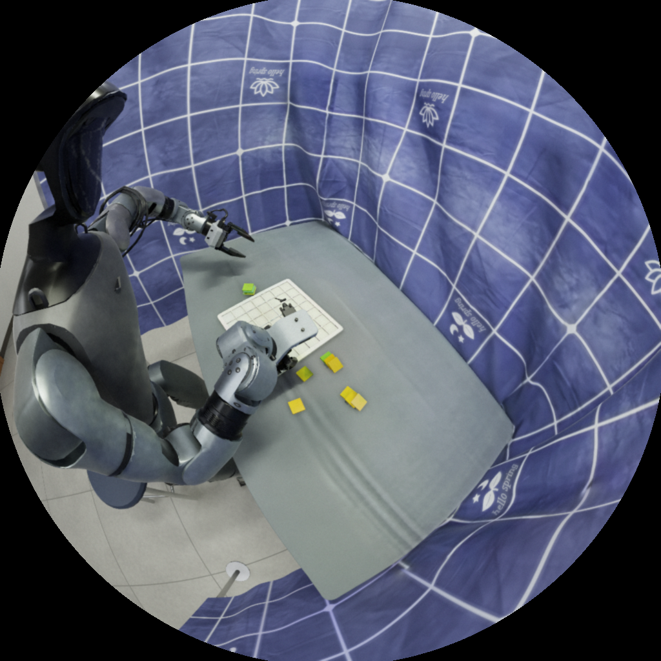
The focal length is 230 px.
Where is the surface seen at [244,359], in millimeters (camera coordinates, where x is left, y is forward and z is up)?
(94, 243, -32)

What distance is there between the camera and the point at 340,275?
0.691m

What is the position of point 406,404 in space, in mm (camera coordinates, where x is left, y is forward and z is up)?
(-167, 470, -162)

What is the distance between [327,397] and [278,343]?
0.568 ft

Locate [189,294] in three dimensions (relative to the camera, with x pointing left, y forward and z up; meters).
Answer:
(0.398, 0.566, 0.101)

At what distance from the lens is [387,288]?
2.256 feet

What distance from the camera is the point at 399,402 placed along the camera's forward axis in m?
0.471

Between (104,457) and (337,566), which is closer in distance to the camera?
(104,457)

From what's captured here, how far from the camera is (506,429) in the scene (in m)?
0.449

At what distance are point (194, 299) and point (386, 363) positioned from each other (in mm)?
529

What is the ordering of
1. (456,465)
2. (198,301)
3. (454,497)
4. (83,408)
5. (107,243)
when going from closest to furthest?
(83,408)
(107,243)
(454,497)
(456,465)
(198,301)

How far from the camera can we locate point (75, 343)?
10.8 cm

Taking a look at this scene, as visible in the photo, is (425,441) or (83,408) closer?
(83,408)

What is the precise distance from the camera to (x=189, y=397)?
0.551 metres

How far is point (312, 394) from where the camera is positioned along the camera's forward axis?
1.499 ft

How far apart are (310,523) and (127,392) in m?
0.353

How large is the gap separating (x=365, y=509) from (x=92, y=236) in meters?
0.591

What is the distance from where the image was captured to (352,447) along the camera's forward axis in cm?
40.1

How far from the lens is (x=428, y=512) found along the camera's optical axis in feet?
1.080

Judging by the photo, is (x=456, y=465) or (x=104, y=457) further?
(x=456, y=465)

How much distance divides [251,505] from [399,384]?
92.8 cm

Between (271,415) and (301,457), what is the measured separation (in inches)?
3.94

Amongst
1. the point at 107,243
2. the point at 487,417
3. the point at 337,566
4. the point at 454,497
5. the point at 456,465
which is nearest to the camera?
the point at 107,243
